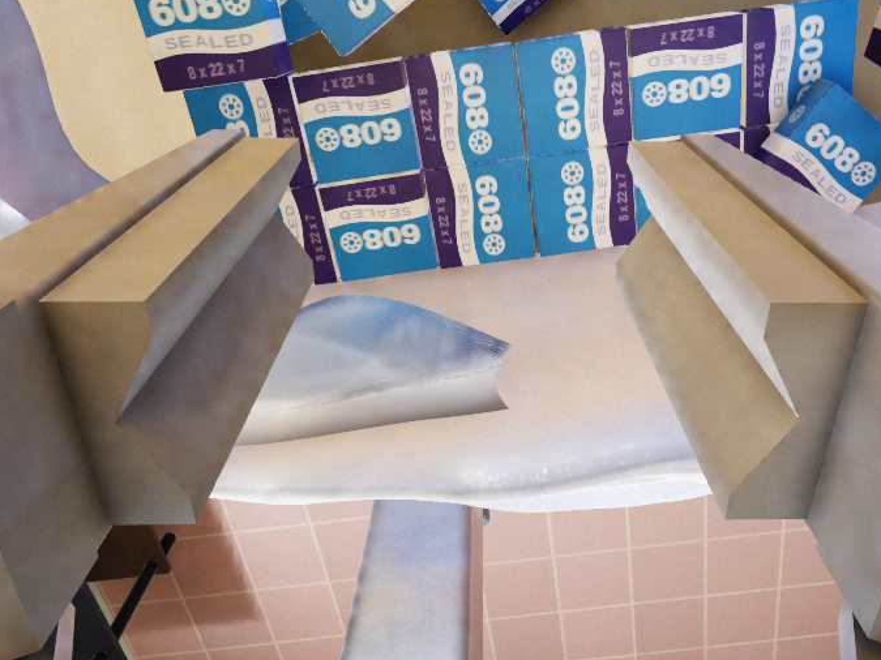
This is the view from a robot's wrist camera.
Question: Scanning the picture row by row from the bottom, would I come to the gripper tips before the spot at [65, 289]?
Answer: No

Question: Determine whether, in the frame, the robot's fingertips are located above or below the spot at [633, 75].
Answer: Below

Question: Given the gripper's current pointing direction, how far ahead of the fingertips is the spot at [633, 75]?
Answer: 14.7 cm

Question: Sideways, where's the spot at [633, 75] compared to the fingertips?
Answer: Right 5.4 cm

